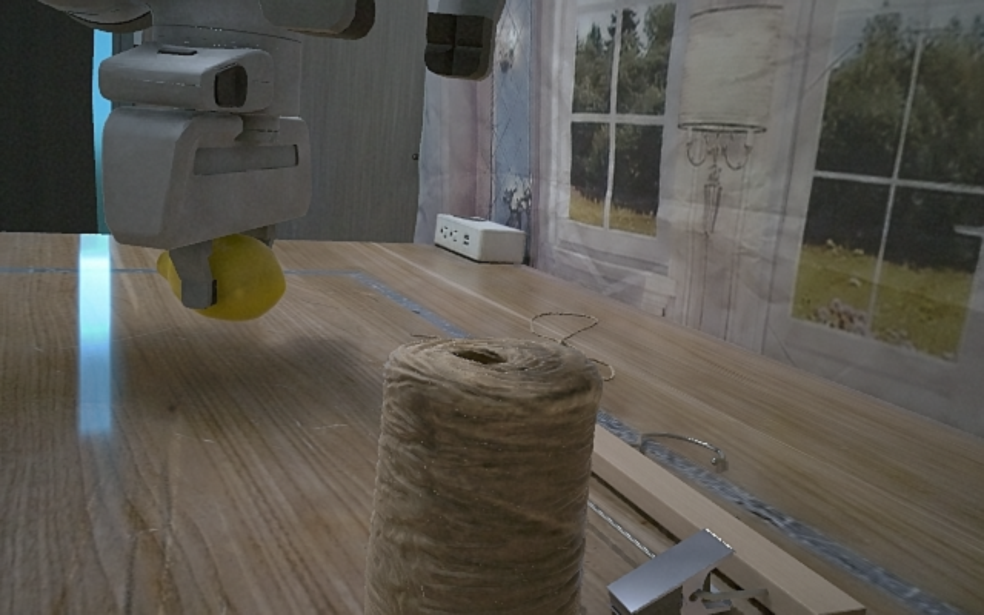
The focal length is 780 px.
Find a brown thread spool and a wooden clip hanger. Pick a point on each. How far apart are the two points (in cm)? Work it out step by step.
Brown thread spool: pixel (506, 468), depth: about 21.9 cm
Wooden clip hanger: pixel (737, 545), depth: about 33.8 cm
Difference across the image: about 11.7 cm
Depth difference = 33.8 - 21.9 = 11.9 cm
Distance = sqrt(difference across the image^2 + depth difference^2) = sqrt(11.7^2 + 11.9^2) = 16.7 cm
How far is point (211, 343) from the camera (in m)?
0.586
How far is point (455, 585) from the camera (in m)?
0.222
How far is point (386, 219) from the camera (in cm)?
239.7
